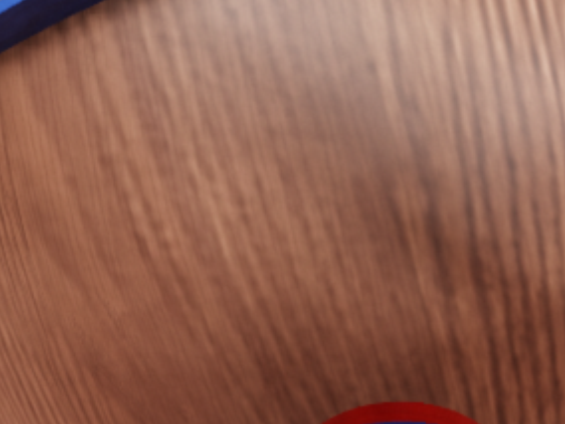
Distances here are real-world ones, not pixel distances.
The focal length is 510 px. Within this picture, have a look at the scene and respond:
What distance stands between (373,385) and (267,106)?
0.084 meters

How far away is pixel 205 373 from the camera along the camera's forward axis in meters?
0.155

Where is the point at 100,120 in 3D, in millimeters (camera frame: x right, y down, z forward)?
(-56, -26, 147)

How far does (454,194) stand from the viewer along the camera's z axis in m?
0.127

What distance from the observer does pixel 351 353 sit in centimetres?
14.3

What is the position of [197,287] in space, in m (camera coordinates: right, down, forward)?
(-0.025, 0.022, 0.150)

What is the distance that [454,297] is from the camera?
133 mm

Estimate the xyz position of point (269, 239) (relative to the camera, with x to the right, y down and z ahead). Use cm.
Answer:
(-0.4, 0.8, 14.2)

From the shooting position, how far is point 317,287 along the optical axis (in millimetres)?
141

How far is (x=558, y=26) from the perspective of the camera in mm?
112

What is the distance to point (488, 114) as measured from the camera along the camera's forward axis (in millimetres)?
121

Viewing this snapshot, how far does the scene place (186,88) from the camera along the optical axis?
0.456 feet

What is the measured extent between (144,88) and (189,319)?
0.068m

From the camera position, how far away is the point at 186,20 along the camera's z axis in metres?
0.136

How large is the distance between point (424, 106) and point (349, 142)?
0.85 inches

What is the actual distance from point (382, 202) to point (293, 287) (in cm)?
3.5
